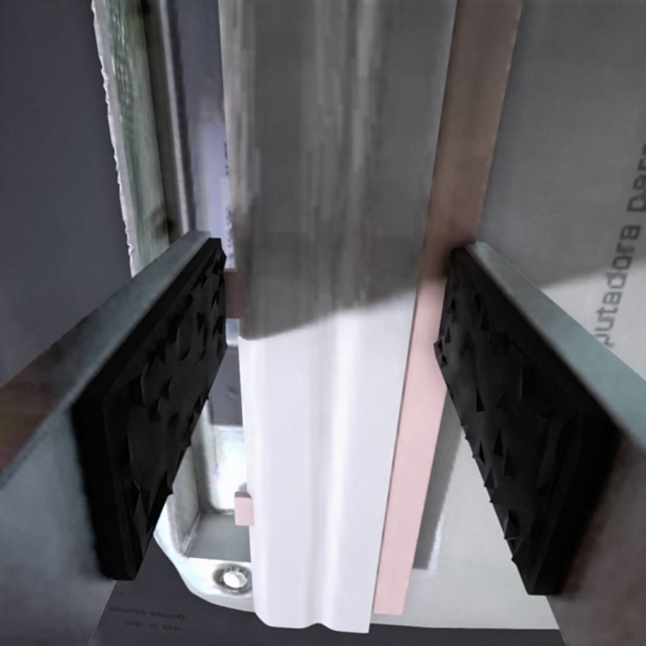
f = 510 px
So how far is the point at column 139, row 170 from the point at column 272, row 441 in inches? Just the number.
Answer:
2.7
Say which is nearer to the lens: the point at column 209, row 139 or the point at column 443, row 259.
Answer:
point at column 443, row 259
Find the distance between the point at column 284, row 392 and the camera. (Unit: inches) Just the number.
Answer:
4.1
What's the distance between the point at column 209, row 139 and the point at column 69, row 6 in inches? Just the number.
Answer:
1.8
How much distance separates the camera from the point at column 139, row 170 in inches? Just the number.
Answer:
4.6
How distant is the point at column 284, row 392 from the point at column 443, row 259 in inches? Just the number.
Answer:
1.6
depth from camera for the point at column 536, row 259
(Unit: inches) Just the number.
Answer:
4.5
